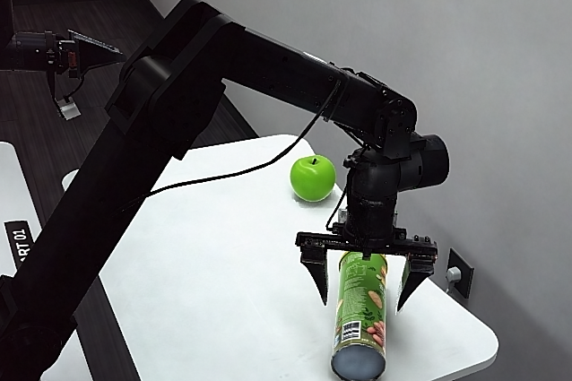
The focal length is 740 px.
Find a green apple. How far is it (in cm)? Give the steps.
Pixel: (309, 179)
Edges: (289, 178), (336, 178)
Span in pixels = 336 - 289 = 47 px
Physical span ~ 8.0 cm
Distance = focal length * physical span / span in pixels = 740 * 8.0 / 47 = 126.0 cm
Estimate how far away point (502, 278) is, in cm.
153.7
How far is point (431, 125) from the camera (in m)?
1.666
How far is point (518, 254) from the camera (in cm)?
146.9
